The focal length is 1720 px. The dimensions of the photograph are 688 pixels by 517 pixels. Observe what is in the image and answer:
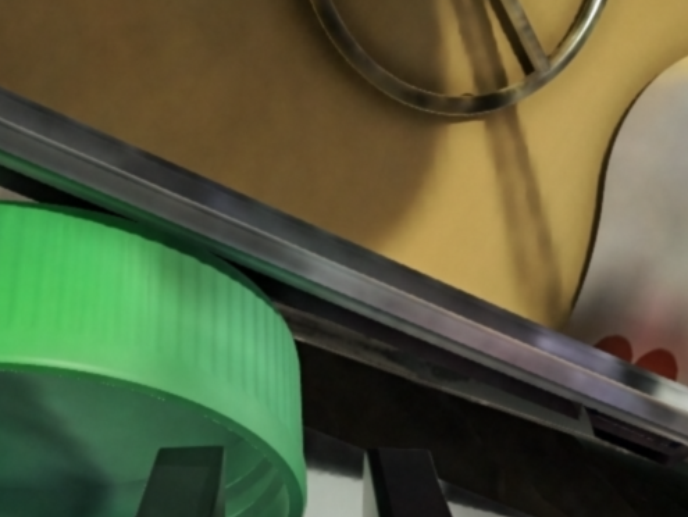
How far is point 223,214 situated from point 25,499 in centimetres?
5.8

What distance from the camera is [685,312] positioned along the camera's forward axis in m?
0.597

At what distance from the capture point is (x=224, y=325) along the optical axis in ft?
0.519

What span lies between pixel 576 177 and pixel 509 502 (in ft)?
1.206

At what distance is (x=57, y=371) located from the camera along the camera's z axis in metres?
0.146

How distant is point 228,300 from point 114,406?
3.0 centimetres

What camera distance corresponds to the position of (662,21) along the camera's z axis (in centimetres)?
64.9

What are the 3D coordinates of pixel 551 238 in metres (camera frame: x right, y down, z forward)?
(0.077, -0.007, 0.639)

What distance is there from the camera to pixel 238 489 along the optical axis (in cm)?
18.9

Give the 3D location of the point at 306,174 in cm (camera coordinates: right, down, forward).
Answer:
(-1.3, -2.8, 57.9)

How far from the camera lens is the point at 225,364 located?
0.512ft

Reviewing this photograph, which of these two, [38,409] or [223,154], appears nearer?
[38,409]

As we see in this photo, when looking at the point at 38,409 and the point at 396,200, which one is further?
the point at 396,200

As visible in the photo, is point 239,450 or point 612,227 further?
point 612,227

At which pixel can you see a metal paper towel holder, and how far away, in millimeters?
[423, 97], 586 millimeters

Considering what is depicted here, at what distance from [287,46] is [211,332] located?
41.8 centimetres

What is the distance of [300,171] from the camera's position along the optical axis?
1.896 feet

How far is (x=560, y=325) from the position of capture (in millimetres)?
648
